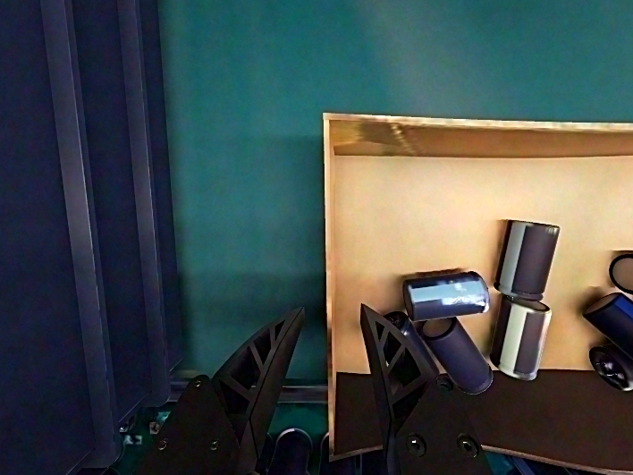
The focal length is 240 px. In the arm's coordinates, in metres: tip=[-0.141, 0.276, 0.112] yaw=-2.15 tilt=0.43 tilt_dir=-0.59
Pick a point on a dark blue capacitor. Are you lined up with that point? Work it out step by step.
Dark blue capacitor: pixel (620, 322)
Going straight down, the gripper lands at: (335, 288)
Error right in the picture ≈ 0.230 m
Error up in the picture ≈ -0.021 m
Picture right, in the arm's axes = (cos(yaw), sin(yaw)) = (cos(-2.15), sin(-2.15)) = (-0.547, -0.837)
Picture up, in the arm's axes = (-sin(yaw), cos(yaw)) = (0.837, -0.547)
Move = error right × picture right + error up × picture up = 0.230 × (-0.547, -0.837) + (-0.021) × (0.837, -0.547) = (-0.143, -0.181) m
New position = tip + move = (-0.141, 0.276) + (-0.143, -0.181) = (-0.284, 0.095) m
Length of the move = √((-0.143)² + (-0.181)²) = 0.231 m
Lined up (within 0.02 m)? 0.231 ≥ 0.02, so no
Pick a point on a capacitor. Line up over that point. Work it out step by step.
Capacitor: pixel (465, 368)
Going straight down, the gripper lands at: (335, 288)
Error right in the picture ≈ 0.107 m
Error up in the picture ≈ -0.060 m
Picture right, in the arm's axes = (cos(yaw), sin(yaw)) = (cos(-2.15), sin(-2.15)) = (-0.547, -0.837)
Picture up, in the arm's axes = (-sin(yaw), cos(yaw)) = (0.837, -0.547)
Move = error right × picture right + error up × picture up = 0.107 × (-0.547, -0.837) + (-0.060) × (0.837, -0.547) = (-0.109, -0.057) m
New position = tip + move = (-0.141, 0.276) + (-0.109, -0.057) = (-0.250, 0.219) m
Length of the move = √((-0.109)² + (-0.057)²) = 0.123 m
Lined up already (within 0.02 m)? 0.123 ≥ 0.02, so no
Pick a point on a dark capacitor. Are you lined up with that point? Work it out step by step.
Dark capacitor: pixel (529, 267)
Going straight down, the gripper lands at: (335, 288)
Error right in the picture ≈ 0.153 m
Error up in the picture ≈ 0.024 m
Picture right, in the arm's axes = (cos(yaw), sin(yaw)) = (cos(-2.15), sin(-2.15)) = (-0.547, -0.837)
Picture up, in the arm's axes = (-sin(yaw), cos(yaw)) = (0.837, -0.547)
Move = error right × picture right + error up × picture up = 0.153 × (-0.547, -0.837) + 0.024 × (0.837, -0.547) = (-0.064, -0.141) m
New position = tip + move = (-0.141, 0.276) + (-0.064, -0.141) = (-0.205, 0.135) m
Length of the move = √((-0.064)² + (-0.141)²) = 0.155 m
Lined up (within 0.02 m)? 0.155 ≥ 0.02, so no
